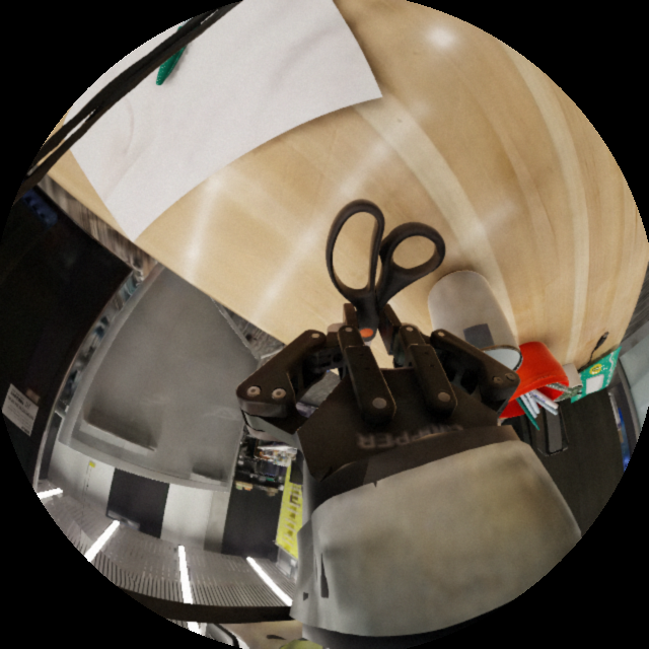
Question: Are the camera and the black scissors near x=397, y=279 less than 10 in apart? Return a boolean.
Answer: True

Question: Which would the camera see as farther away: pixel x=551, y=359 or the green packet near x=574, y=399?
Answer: The green packet near x=574, y=399.

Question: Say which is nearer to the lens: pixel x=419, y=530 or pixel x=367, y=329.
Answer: Pixel x=419, y=530.

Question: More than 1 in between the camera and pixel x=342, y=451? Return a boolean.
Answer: True

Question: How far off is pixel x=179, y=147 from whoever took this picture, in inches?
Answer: 4.9 in.

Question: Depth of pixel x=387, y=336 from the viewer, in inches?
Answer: 5.7 in.

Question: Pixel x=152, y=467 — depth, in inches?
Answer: 28.7 in.

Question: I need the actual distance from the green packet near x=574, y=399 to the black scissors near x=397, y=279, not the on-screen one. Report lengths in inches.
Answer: 31.4 in.

